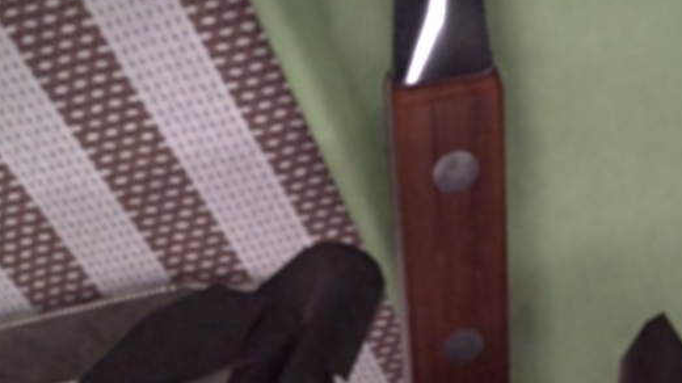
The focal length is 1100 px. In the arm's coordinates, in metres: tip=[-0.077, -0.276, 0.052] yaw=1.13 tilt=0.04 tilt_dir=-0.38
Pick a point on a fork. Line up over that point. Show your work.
Fork: at (429, 63)
Where the gripper would land: (491, 311)
Gap right in the image ≈ -0.005 m
Gap up in the image ≈ 0.034 m
Image right, in the arm's axes = (cos(yaw), sin(yaw)) = (cos(1.13), sin(1.13)) = (0.427, 0.904)
Image up, in the arm's axes = (-sin(yaw), cos(yaw)) = (-0.904, 0.427)
Move = gap right × image right + gap up × image up = -0.005 × (0.427, 0.904) + 0.034 × (-0.904, 0.427) = (-0.033, 0.010) m
Target = tip + move = (-0.077, -0.276) + (-0.033, 0.010) = (-0.110, -0.266) m
Distance to move = √((-0.033)² + 0.010²) = 0.034 m
Lined up to begin with (within 0.02 m)? 0.034 ≥ 0.02, so no
